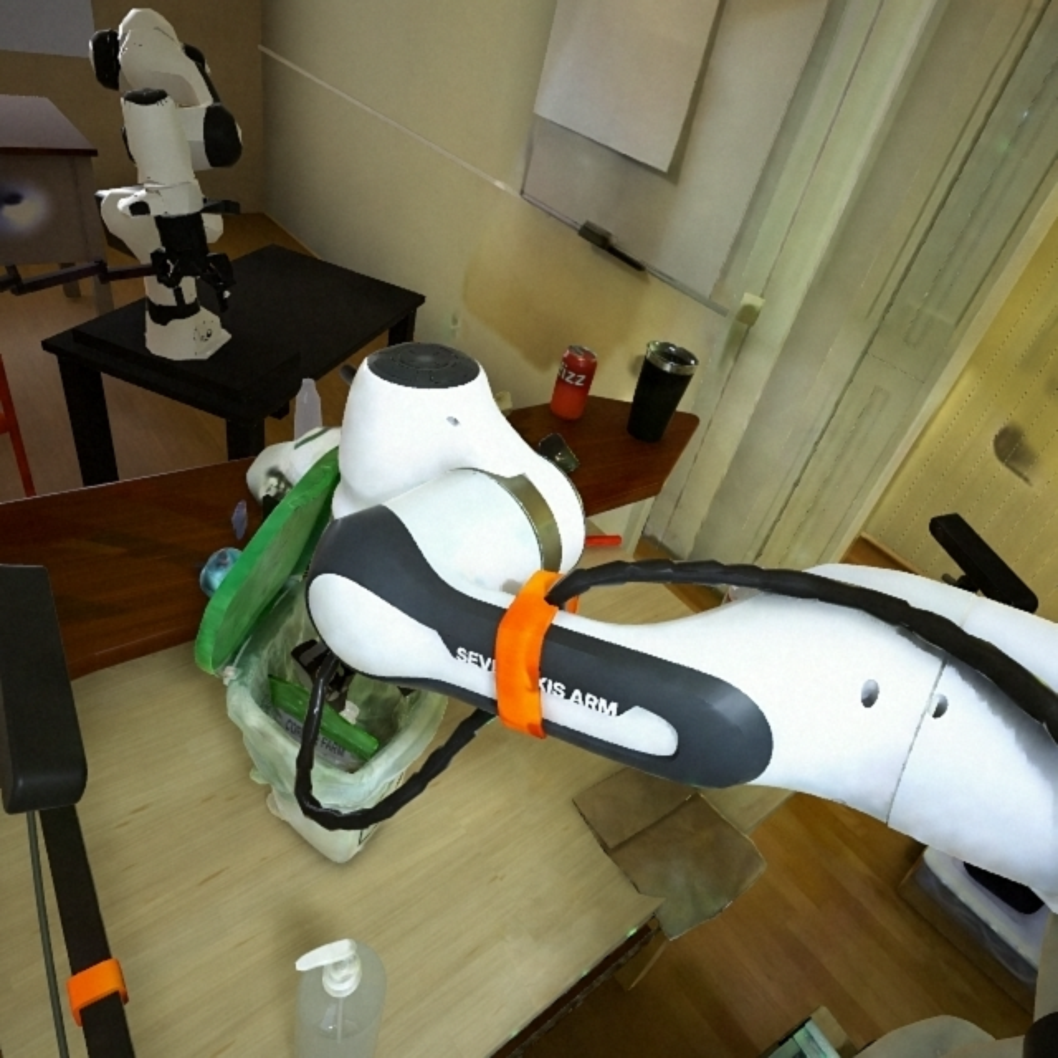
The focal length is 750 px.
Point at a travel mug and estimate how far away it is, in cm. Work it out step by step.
Location: (668, 369)
Endpoints: (631, 436), (677, 345)
Size in the image = sqrt((677 - 631)**2 + (436 - 345)**2) = 102 px
True size ~ 19.1 cm
Distance = focal length * true size / size in the image = 750 * 19.1 / 102 = 140.4 cm
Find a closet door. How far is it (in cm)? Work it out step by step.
Location: (977, 205)
Endpoints: (904, 281), (965, 313)
Size in the image = sqrt((965 - 904)**2 + (313 - 281)**2) = 69 px
True size ~ 17.7 cm
Distance = focal length * true size / size in the image = 750 * 17.7 / 69 = 192.4 cm
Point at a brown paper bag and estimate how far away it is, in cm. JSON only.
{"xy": [657, 857], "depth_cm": 93.1}
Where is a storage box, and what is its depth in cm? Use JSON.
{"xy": [997, 954], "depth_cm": 180.0}
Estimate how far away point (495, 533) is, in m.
0.413
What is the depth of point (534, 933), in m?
0.838
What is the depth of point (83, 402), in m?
2.030
